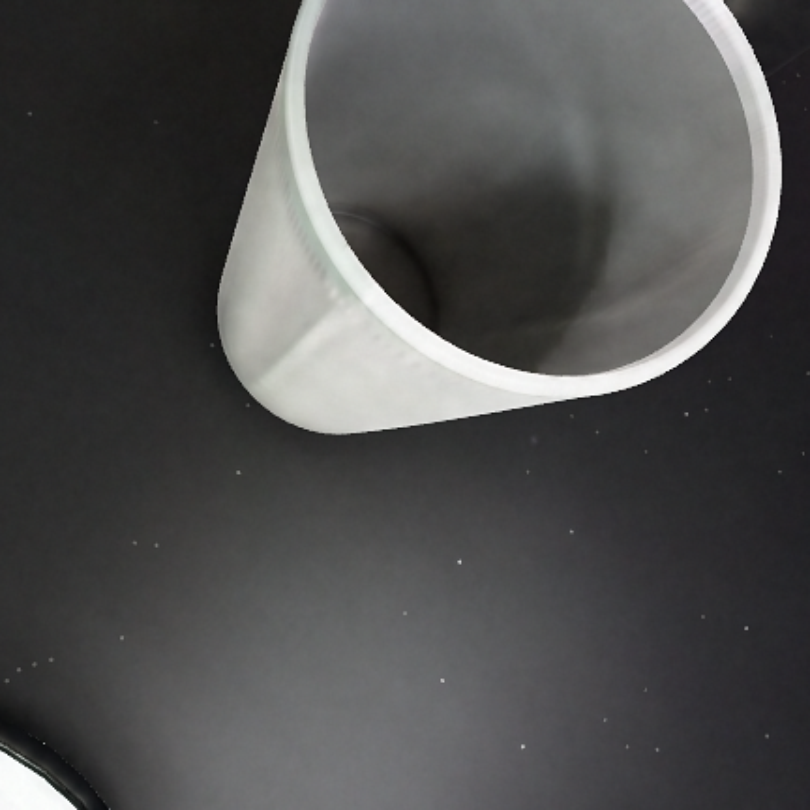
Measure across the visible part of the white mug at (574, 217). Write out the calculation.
True size ~ 9.1 cm
Endpoints: (238, 217), (775, 217)
Size in pixels = 775 - 238 = 537 px
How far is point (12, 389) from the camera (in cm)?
22.2
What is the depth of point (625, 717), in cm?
25.2
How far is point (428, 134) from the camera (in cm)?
20.3
